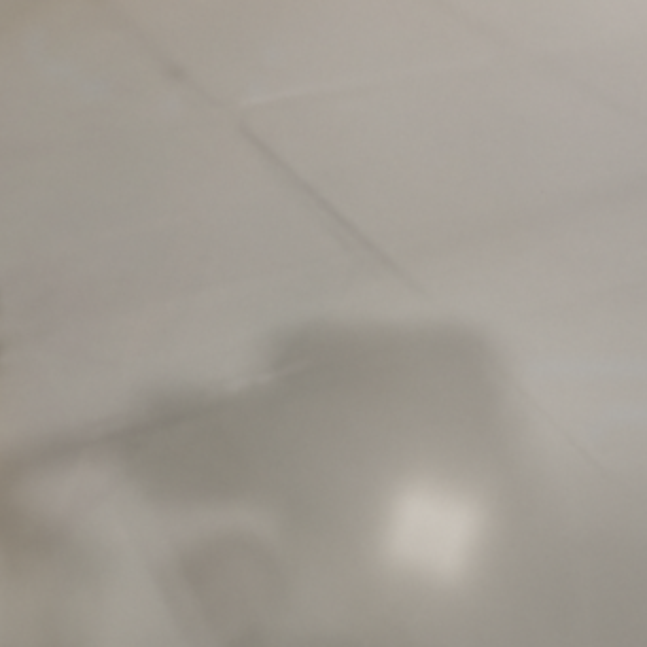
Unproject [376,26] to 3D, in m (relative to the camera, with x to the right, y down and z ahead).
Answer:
(0.017, -0.109, 0.308)

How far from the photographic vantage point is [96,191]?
8.55 inches

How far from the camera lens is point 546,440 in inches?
6.66

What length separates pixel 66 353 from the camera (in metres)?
0.17

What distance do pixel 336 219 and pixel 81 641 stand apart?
0.437ft

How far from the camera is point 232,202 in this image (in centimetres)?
22.0

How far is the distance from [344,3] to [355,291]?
16.9 cm

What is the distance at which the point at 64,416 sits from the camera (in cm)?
15.8

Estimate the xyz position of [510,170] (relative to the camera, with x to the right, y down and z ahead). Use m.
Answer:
(0.053, -0.044, 0.244)

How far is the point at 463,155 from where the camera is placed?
247 millimetres

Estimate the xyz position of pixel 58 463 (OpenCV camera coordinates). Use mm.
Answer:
(-54, 28, 149)

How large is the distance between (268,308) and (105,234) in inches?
2.02

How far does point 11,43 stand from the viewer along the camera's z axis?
27.5 centimetres

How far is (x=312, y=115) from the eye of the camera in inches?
10.13

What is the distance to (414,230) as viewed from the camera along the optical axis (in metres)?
0.22

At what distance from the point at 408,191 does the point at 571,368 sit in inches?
2.88

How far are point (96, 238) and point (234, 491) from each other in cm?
8.8
